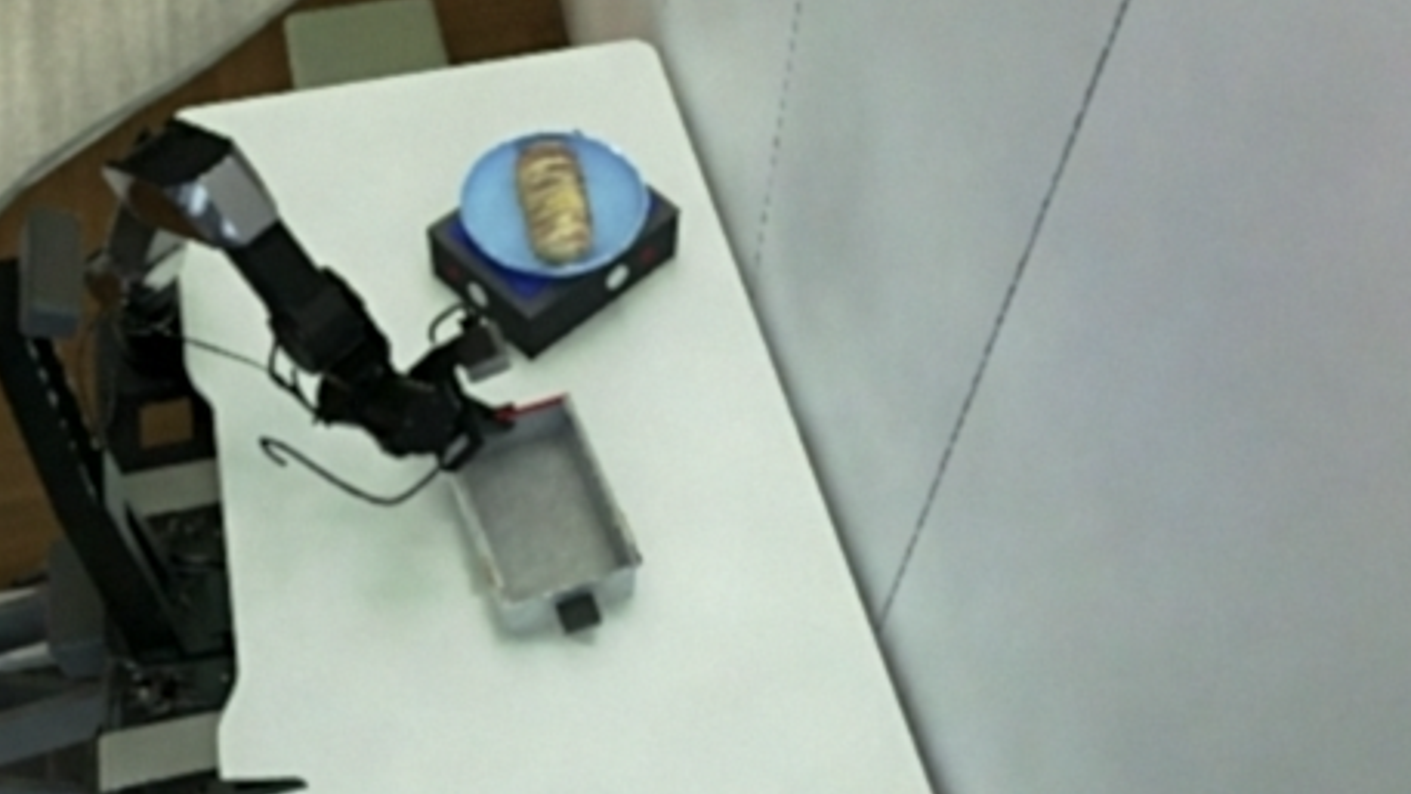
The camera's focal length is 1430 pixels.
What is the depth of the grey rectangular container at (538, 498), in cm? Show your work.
True size ≈ 23.1 cm
Edges: (503, 404), (587, 629)
Apparent size = √((587 − 503)² + (629 − 404)²) = 240 px
Depth = focal length × true size ÷ apparent size = 1430 × 23.1 ÷ 240 = 137.6 cm
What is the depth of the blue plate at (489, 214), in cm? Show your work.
True size ≈ 19.7 cm
Edges: (460, 202), (648, 202)
Apparent size = 648 − 460 = 188 px
Depth = focal length × true size ÷ apparent size = 1430 × 19.7 ÷ 188 = 149.8 cm
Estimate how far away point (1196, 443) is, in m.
0.74
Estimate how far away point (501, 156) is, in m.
1.53
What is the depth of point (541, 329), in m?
1.46
